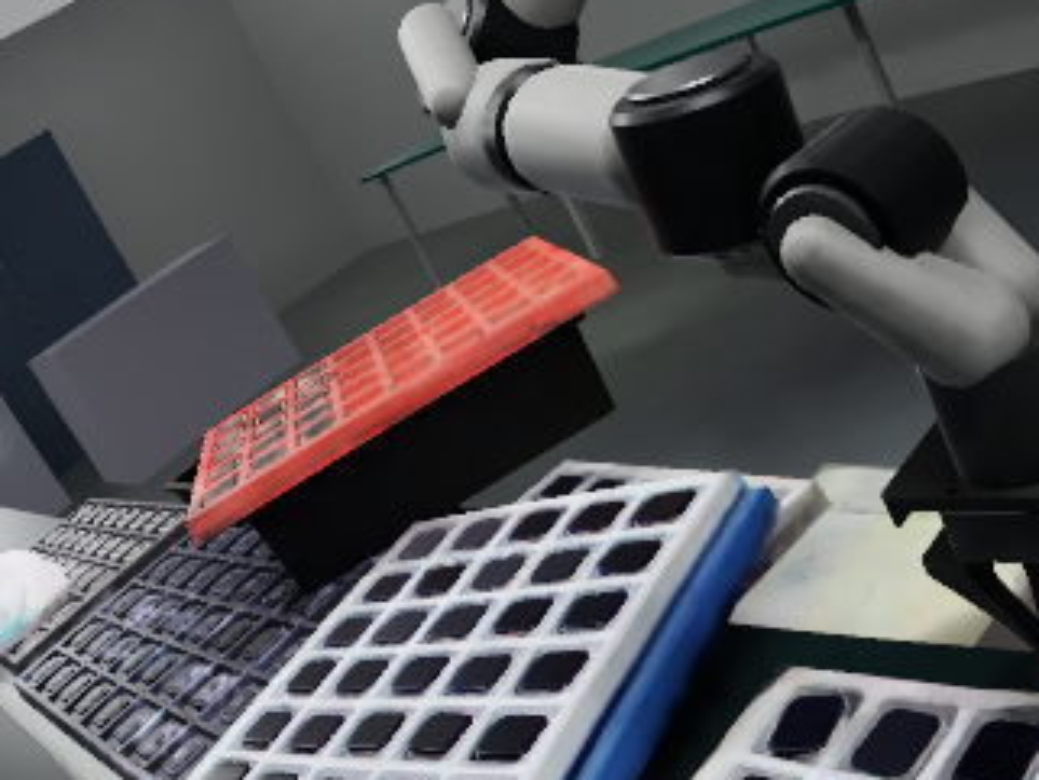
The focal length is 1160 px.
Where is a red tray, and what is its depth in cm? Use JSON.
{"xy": [454, 347], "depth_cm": 112.9}
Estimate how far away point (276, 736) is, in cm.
77.2
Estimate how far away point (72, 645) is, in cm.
135.1
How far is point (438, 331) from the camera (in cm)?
118.4
